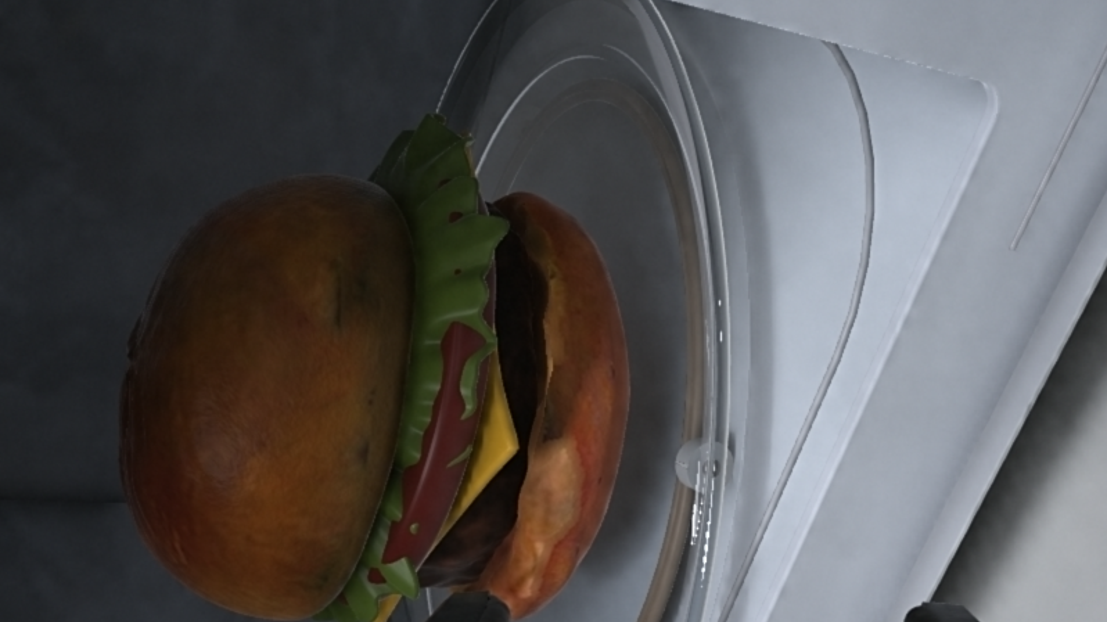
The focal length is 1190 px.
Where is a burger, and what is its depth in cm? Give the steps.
Pixel: (481, 338)
Edges: (120, 385), (627, 359)
Size in the image = √((627 - 120)² + (385 - 359)²) = 508 px
True size ≈ 10.8 cm
Distance = focal length · true size / size in the image = 1190 · 10.8 / 508 = 25.3 cm
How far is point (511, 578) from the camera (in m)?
0.262
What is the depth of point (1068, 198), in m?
0.188
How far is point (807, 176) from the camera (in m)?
0.219
